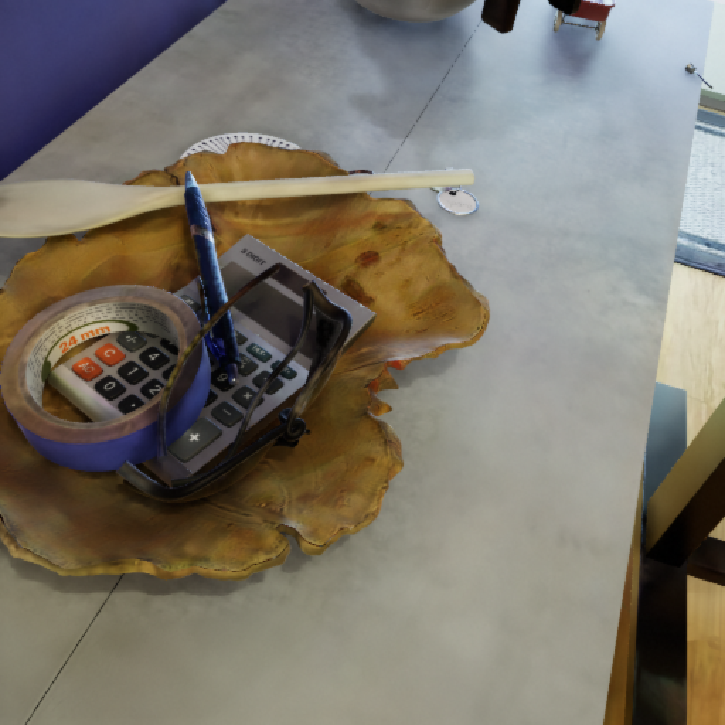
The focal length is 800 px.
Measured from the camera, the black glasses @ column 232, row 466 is 0.330 m away.
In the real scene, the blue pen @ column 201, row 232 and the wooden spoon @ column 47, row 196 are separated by 0.100 m, point to point.
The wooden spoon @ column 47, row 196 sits 0.459 m from the camera.
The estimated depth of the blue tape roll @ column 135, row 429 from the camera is 0.349 m.
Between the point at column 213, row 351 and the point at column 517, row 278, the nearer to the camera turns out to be the point at column 213, row 351.
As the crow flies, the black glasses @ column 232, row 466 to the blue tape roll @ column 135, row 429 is 0.052 m.
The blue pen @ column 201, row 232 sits 0.434 m from the camera.
